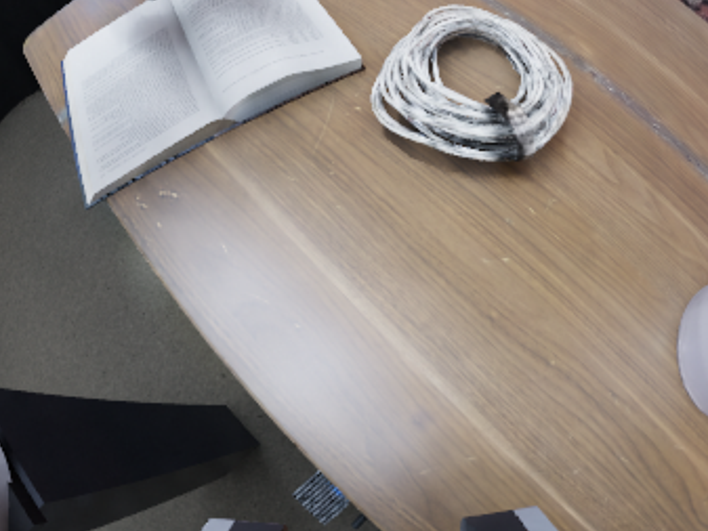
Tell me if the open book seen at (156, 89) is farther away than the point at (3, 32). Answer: No.
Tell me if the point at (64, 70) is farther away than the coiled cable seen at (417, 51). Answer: Yes.
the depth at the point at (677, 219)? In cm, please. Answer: Estimated at 37.2 cm.
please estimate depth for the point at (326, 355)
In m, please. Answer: Estimated at 0.354 m.
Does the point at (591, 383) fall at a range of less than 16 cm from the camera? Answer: No.
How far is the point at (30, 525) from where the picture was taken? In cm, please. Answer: About 29.6 cm.
